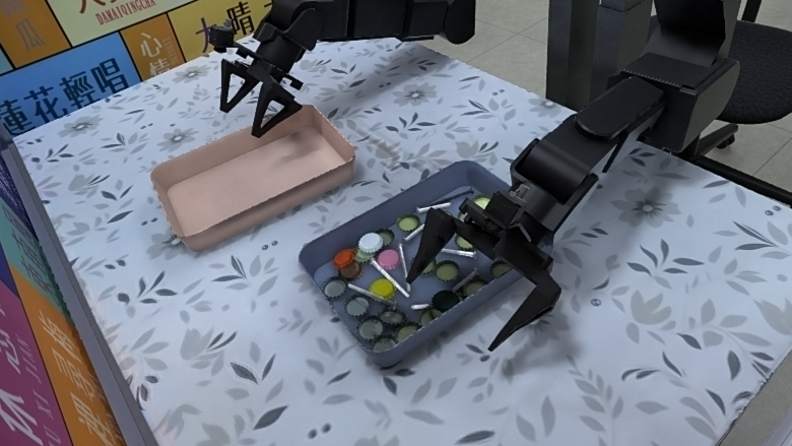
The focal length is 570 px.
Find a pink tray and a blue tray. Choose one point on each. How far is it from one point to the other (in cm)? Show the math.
Pink tray: at (199, 205), depth ~ 82.1 cm
Blue tray: at (458, 175), depth ~ 76.7 cm
Gap across the image ~ 37.0 cm
Depth gap = 82.1 - 76.7 = 5.4 cm
Distance = sqrt(gap across the image**2 + depth gap**2) = sqrt(37.0**2 + 5.4**2) = 37.4 cm
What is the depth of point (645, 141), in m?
0.65
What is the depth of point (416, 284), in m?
0.66
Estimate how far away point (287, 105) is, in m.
0.81
